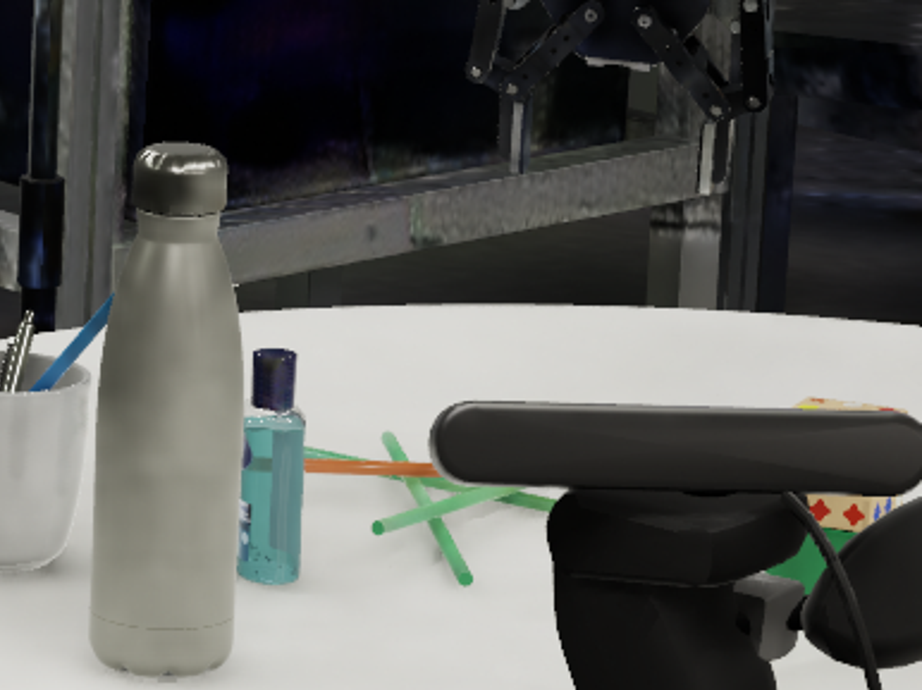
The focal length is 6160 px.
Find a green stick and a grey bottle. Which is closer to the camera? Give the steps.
Green stick: pixel (445, 509), depth: about 320.7 cm
Grey bottle: pixel (185, 328), depth: about 289.8 cm
Comparison: 289.8 < 320.7
Closer: grey bottle
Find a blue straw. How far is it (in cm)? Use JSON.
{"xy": [91, 330], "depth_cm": 306.1}
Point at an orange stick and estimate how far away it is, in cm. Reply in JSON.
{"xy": [409, 469], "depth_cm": 327.2}
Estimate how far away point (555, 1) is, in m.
2.972
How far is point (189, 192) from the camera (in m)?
2.890
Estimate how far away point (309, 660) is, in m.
2.984
